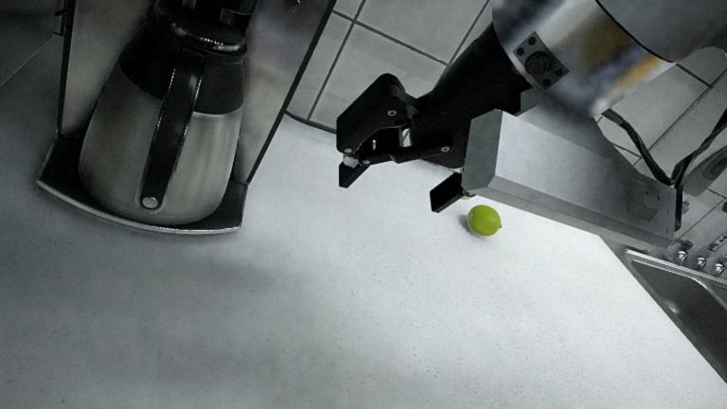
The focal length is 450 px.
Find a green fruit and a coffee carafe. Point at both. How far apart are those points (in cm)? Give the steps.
Green fruit: at (478, 222), depth ~ 80.7 cm
Coffee carafe: at (141, 167), depth ~ 43.0 cm
Offset in the image plane ~ 42.2 cm
Depth offset = 80.7 - 43.0 = 37.7 cm
Distance = sqrt(offset in the image plane**2 + depth offset**2) = sqrt(42.2**2 + 37.7**2) = 56.6 cm
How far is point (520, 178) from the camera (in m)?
0.196
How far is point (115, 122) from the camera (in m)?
0.419
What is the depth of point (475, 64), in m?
0.258
